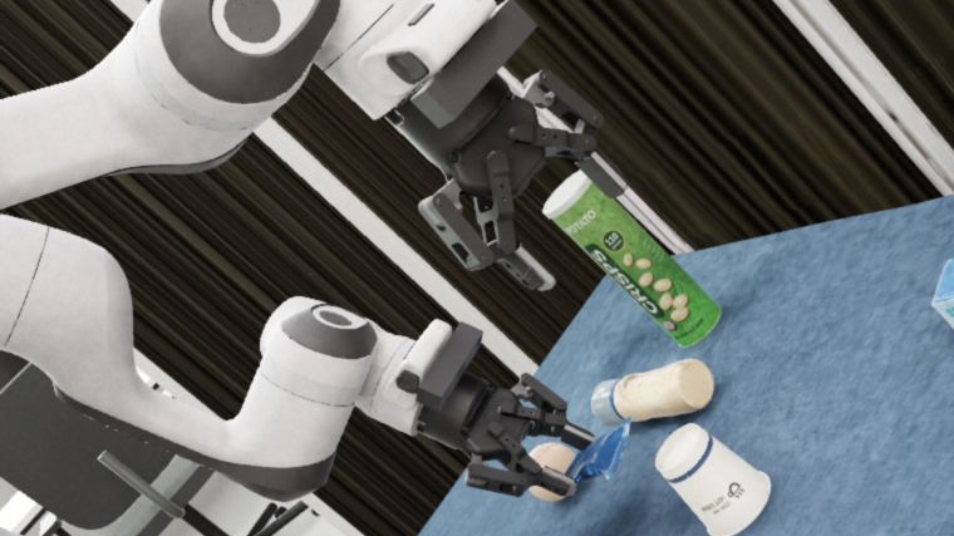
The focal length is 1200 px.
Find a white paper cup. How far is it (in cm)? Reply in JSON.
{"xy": [741, 498], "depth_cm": 105.9}
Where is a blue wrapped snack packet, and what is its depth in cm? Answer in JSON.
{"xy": [606, 450], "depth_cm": 116.7}
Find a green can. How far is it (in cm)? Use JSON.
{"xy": [642, 280], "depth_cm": 137.3}
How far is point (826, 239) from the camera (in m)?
1.367
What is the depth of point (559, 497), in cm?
133.8
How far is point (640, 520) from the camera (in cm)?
120.4
